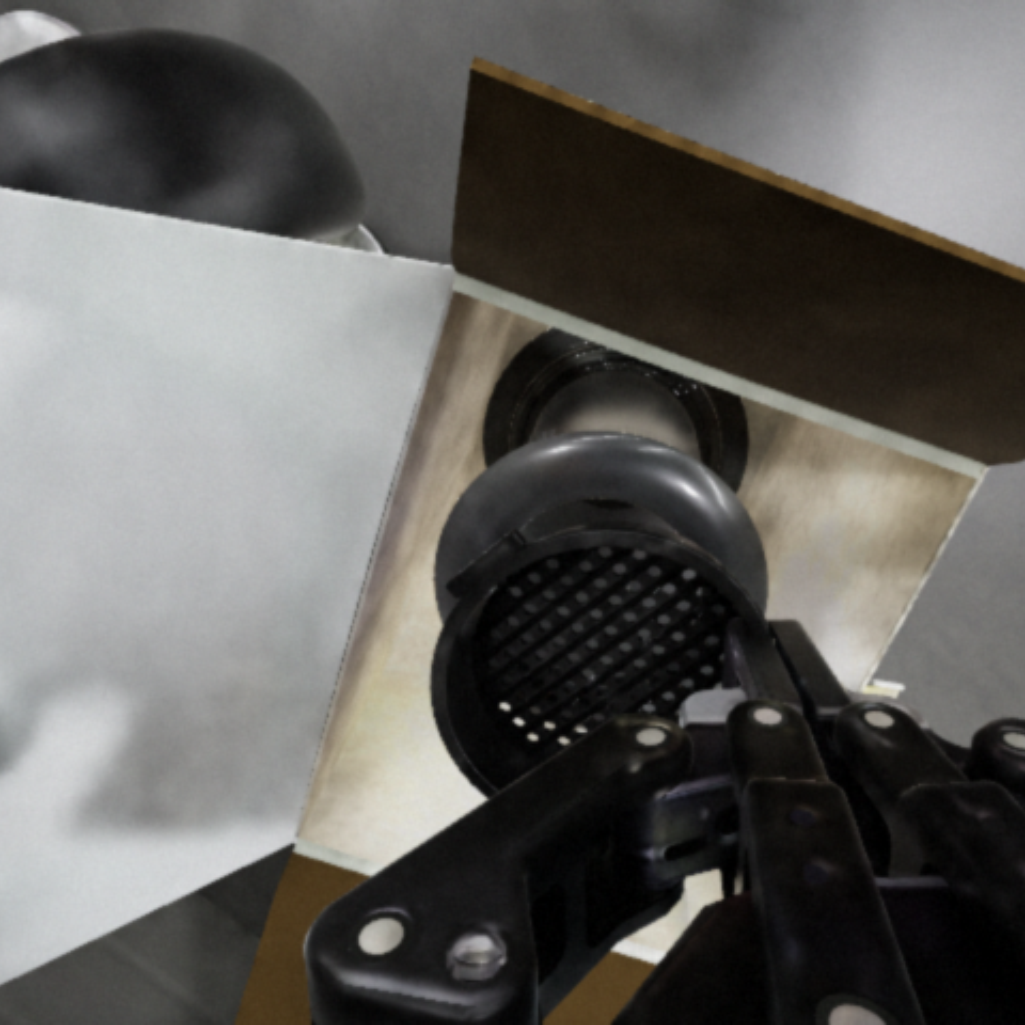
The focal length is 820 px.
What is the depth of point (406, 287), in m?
0.148
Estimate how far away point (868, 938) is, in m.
0.076
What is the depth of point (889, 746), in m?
0.115
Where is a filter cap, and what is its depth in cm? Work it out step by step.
Position in the image: (460, 701)
Endpoints: (429, 692), (731, 572)
Span in pixels = sqrt((731 - 429)**2 + (692 - 572)**2) = 325 px
True span ~ 6.6 cm
Distance = focal length * true span / span in pixels = 820 * 6.6 / 325 = 16.7 cm
